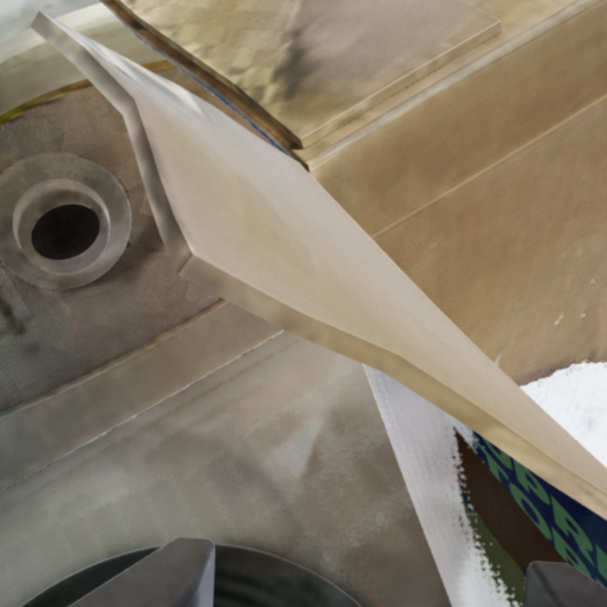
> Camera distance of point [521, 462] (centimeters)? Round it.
13 cm
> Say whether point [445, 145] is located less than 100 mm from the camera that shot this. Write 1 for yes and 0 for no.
0
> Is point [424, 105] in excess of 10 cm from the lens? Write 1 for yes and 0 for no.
1
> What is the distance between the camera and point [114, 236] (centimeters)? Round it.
48 cm
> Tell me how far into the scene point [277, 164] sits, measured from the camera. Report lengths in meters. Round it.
0.18 m
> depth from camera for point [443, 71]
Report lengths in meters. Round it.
0.21 m
